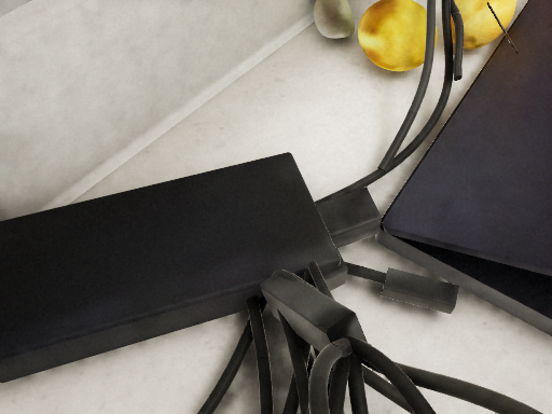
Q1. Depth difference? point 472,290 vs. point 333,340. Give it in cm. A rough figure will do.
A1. 7

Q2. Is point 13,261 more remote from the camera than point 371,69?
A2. no

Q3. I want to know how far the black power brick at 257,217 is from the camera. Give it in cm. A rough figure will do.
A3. 27

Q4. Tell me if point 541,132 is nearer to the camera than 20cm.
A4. no

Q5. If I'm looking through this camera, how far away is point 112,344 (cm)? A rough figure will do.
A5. 25

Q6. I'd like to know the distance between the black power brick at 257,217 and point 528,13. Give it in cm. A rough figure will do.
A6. 25

